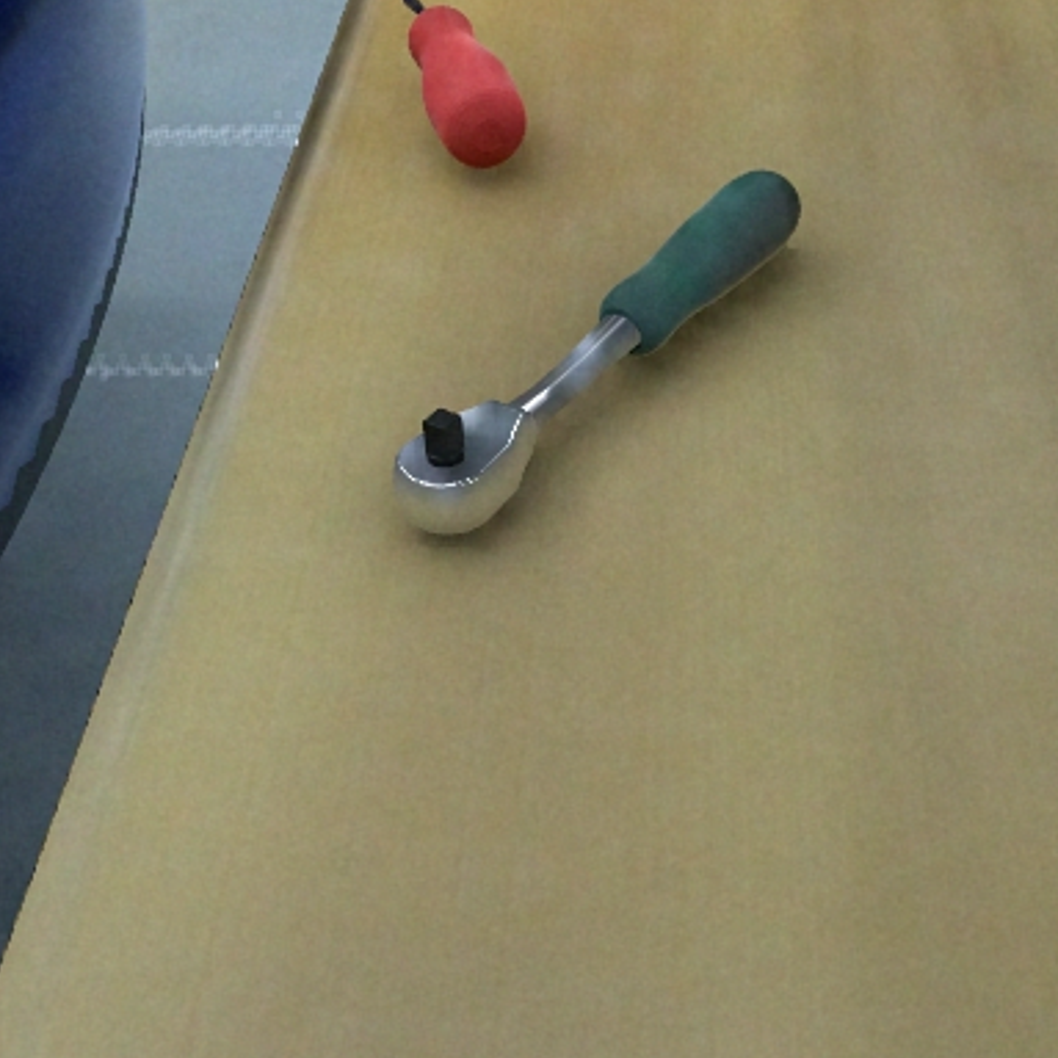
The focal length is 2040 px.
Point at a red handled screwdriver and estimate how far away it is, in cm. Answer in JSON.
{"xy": [451, 70], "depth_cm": 60.1}
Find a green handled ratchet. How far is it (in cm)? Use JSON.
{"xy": [470, 470], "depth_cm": 44.8}
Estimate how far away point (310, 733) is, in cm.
40.7
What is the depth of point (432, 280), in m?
0.554
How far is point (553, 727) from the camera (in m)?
0.403
